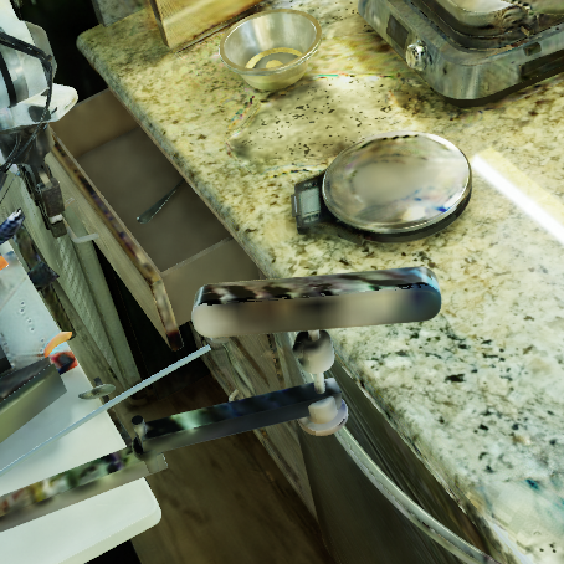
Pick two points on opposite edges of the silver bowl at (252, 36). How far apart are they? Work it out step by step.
Real size ≈ 13.9 cm
Edge pixels: (220, 53), (321, 27)
Size in pixels = √((321 − 220)² + (53 − 27)²) = 104 px
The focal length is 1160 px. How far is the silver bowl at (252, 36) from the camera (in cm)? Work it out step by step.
Depth = focal length × real size / size in pixels = 1160 × 13.9 / 104 = 155.0 cm
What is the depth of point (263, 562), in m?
2.12
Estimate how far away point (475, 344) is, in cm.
120.6
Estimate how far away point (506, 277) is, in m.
1.25
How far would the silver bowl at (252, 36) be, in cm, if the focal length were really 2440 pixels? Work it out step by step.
Depth = focal length × real size / size in pixels = 2440 × 13.9 / 104 = 326.1 cm
